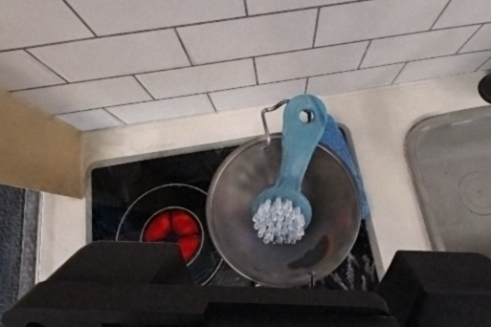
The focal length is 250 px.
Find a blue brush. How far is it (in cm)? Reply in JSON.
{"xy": [293, 210], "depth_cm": 15.8}
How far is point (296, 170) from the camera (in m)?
0.161
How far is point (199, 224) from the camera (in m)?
0.244
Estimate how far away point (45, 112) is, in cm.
22.5
